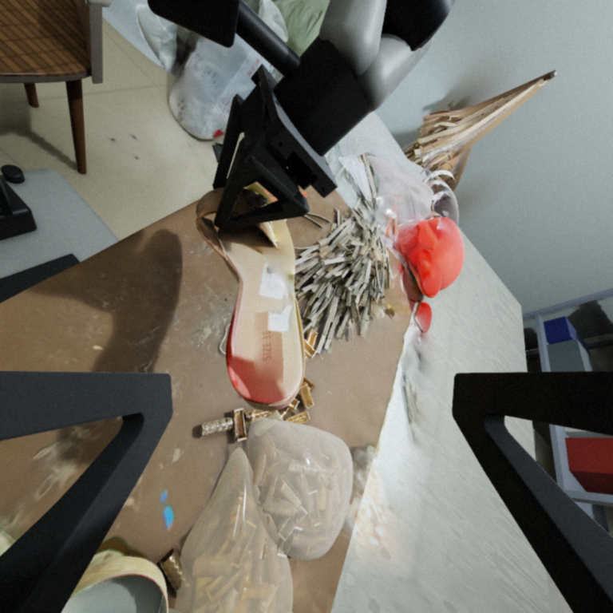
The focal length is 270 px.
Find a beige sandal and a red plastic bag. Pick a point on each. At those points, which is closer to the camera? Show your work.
Beige sandal: at (278, 371), depth ≈ 18.6 cm
Red plastic bag: at (427, 257), depth ≈ 66.5 cm
Compare the depths: 18.6 < 66.5
Closer: beige sandal
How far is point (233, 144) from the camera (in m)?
0.235
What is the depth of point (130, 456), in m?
0.065
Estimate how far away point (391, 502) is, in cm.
41.3
